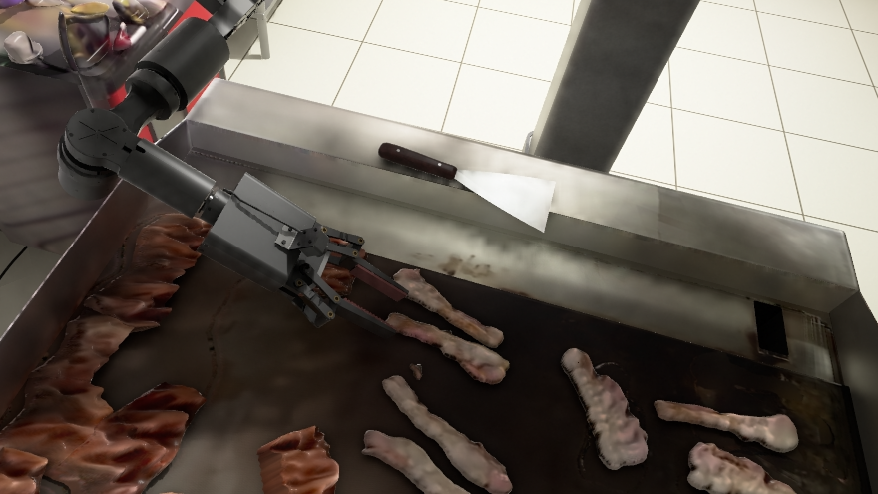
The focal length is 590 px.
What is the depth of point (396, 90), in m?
2.46
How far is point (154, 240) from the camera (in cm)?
74.1
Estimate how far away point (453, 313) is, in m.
0.71
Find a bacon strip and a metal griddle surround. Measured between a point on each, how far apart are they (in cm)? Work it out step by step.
Bacon strip: pixel (435, 299), depth ≈ 71.8 cm
Metal griddle surround: pixel (94, 253), depth ≈ 70.1 cm
Difference in the image plane ≈ 40.9 cm
Depth difference = 71.8 − 70.1 = 1.7 cm
Total distance = √(difference in the image plane² + depth difference²) = √(40.9² + 1.7²) = 40.9 cm
